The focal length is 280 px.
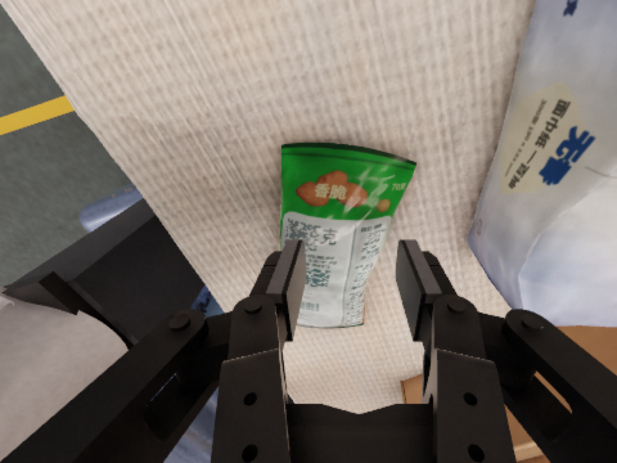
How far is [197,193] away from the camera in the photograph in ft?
0.829

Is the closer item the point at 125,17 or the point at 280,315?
the point at 280,315

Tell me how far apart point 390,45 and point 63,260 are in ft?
1.526

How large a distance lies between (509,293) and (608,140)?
0.360ft

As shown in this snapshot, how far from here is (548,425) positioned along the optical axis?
0.063 meters

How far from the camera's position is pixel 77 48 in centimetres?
20.7

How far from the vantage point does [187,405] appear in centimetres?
8.0

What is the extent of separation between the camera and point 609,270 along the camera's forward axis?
142 mm

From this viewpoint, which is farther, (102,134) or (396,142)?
(102,134)

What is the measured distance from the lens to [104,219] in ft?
2.721

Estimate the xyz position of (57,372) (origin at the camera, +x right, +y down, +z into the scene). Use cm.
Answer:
(-23.5, 13.4, 29.9)

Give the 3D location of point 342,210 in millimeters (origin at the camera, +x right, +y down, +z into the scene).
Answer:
(28, -16, 210)

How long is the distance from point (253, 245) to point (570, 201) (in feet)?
0.789

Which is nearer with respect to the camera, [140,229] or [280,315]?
[280,315]

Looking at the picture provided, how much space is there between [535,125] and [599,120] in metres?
0.040

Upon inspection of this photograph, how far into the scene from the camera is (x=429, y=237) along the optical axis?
24.7 cm

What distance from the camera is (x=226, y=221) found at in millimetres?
264
